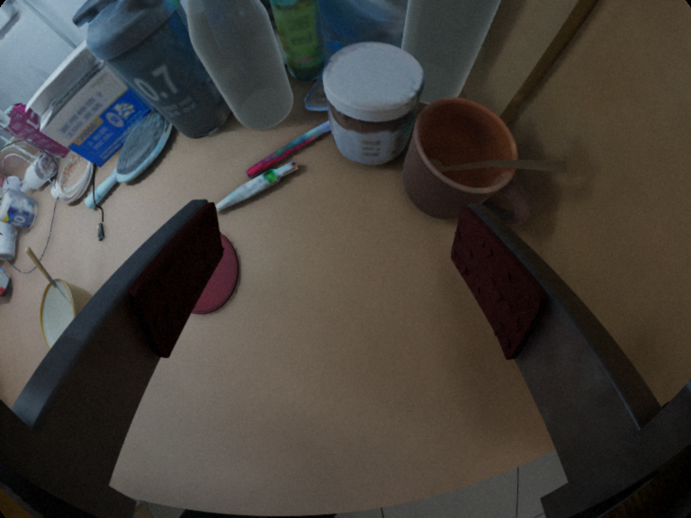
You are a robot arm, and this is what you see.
The light blue hairbrush located at <134, 156> has a depth from the camera of 29 centimeters.
In camera coordinates, the white pen located at <250, 185> has a depth of 29 centimeters.
Between the spoon located at <549, 165> and the frosted bottle located at <241, 74>, the one that lies farther from the camera is the frosted bottle.
Relative to the camera, point <80, 176> sits at a depth of 31 centimeters.
